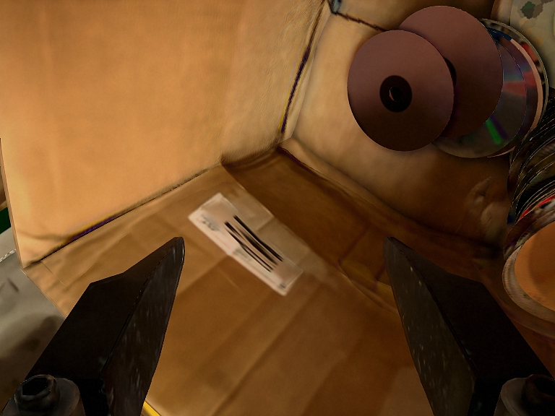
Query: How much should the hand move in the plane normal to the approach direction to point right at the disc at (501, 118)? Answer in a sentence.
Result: It's 19.0 centimeters right and 2.3 centimeters down in the gripper's frame.
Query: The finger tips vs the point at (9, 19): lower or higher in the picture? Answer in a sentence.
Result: In the picture, the finger tips appear lower than the point at (9, 19).
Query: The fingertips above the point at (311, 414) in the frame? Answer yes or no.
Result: Yes.
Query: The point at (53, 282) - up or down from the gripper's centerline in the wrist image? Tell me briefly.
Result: Down from the camera's view.
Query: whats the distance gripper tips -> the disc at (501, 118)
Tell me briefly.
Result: roughly 32.6 centimeters
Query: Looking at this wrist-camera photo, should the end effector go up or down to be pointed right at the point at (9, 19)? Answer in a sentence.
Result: Camera frame says up.
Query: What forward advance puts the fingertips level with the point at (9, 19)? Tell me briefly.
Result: 10.4 centimeters in the pointing direction.
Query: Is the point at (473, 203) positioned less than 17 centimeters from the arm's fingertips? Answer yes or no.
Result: No
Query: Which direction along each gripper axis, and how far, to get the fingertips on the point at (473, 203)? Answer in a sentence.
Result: In the end effector's own frame, reaching the point at (473, 203) takes a move of 19.9 centimeters right, 11.9 centimeters down and 30.0 centimeters forward.
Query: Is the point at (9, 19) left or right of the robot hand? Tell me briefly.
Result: My answer: left.
